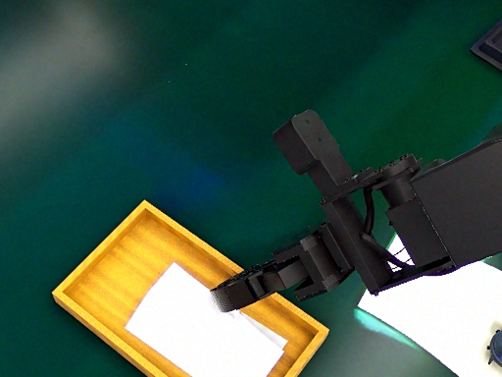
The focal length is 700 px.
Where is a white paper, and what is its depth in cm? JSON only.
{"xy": [207, 337], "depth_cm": 76.1}
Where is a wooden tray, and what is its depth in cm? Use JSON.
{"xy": [106, 334], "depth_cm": 76.6}
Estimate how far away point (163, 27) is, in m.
1.046
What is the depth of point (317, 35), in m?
1.036
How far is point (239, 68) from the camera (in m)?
1.003
